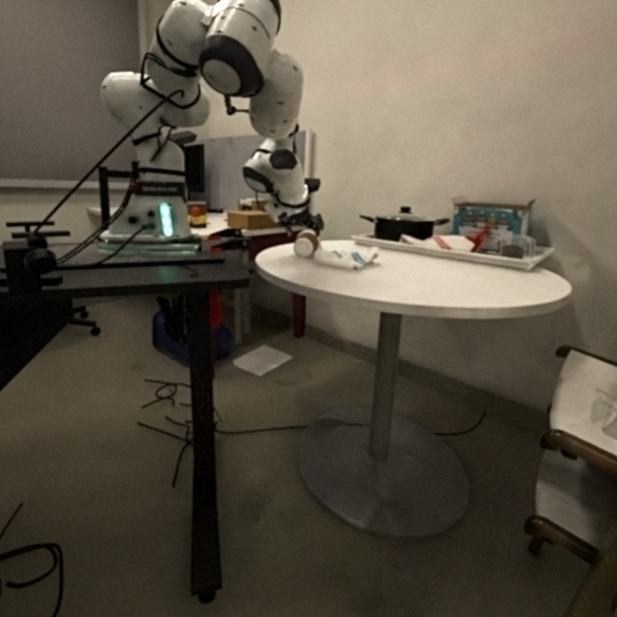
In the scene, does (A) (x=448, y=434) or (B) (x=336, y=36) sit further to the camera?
(B) (x=336, y=36)

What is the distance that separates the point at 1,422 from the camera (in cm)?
146.3

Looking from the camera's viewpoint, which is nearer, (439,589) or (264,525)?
(439,589)

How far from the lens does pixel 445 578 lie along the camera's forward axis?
107.8cm

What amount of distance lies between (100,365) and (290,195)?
159.9cm

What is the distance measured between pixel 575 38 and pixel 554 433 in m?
1.431

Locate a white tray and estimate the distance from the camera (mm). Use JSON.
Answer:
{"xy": [408, 247], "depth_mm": 1336}

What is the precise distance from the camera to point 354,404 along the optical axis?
1.777 m

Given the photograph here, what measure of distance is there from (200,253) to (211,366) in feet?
1.093

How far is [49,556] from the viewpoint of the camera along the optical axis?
1.014 metres

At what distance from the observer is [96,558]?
102.3cm

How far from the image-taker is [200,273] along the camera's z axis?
2.380 feet

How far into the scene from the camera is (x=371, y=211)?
1.891 meters

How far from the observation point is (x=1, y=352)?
69.8 centimetres

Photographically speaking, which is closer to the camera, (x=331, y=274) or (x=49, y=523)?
(x=331, y=274)

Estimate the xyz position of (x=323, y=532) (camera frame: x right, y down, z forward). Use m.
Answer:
(0.023, 0.624, 1.160)

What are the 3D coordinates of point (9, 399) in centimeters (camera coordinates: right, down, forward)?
(-137.6, 38.6, 160.5)

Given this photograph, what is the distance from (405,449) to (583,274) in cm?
93.7
